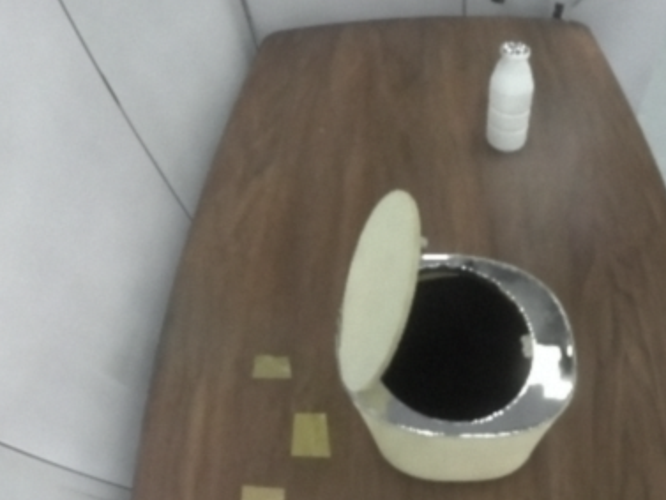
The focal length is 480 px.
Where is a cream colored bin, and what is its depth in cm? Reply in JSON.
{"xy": [363, 340], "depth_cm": 22.5}
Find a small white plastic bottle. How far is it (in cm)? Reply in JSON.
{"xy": [514, 119], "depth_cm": 50.5}
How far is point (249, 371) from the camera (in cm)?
44.7
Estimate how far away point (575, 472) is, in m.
0.382
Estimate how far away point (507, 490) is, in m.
0.380
